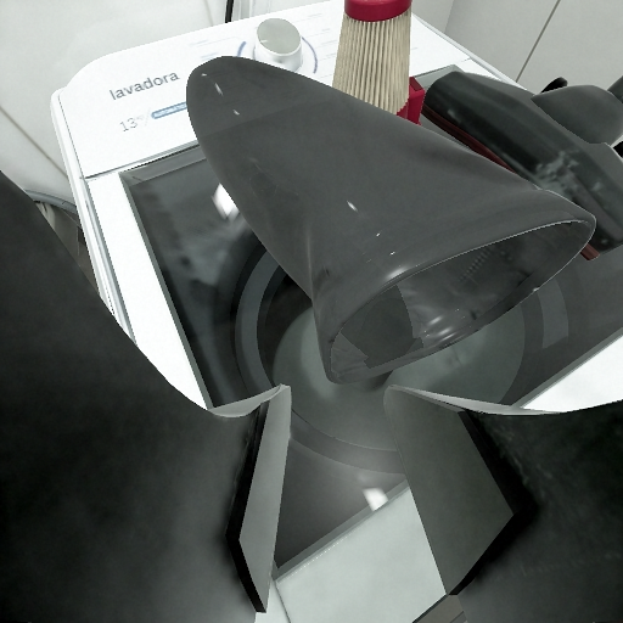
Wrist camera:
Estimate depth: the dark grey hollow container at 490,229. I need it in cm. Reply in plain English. Relative to the camera, the dark grey hollow container at 490,229 sits at a depth of 7.5cm.
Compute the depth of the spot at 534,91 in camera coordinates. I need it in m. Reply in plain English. The distance between the lens and the spot at 534,91 is 0.433m.
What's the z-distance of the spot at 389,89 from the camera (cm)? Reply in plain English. The distance between the lens and the spot at 389,89 is 21.3cm.
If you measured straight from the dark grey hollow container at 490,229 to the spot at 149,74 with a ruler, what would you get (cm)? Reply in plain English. A straight line from the dark grey hollow container at 490,229 to the spot at 149,74 would be 40.9cm long.
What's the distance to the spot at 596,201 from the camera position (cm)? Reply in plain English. Relative to the camera, the spot at 596,201 sits at a depth of 20.6cm.
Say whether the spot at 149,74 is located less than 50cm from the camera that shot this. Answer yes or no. Yes.
